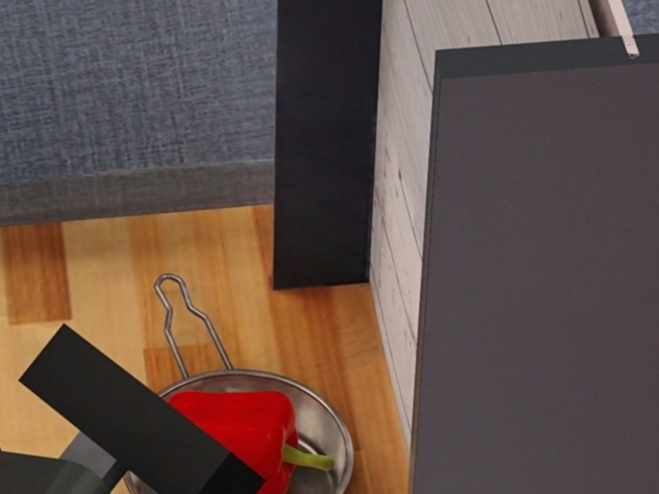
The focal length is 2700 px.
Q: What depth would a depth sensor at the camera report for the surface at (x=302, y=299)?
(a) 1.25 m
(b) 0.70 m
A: a
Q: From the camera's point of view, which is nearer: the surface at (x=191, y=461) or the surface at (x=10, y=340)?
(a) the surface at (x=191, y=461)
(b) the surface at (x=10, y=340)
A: a
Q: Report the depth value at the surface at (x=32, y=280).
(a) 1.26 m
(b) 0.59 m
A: a
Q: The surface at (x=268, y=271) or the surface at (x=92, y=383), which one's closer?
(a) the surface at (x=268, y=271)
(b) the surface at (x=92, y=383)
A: b
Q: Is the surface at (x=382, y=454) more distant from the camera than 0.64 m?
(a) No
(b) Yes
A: b
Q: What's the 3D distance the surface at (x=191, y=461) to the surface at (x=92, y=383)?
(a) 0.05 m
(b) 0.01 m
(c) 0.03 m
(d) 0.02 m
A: a
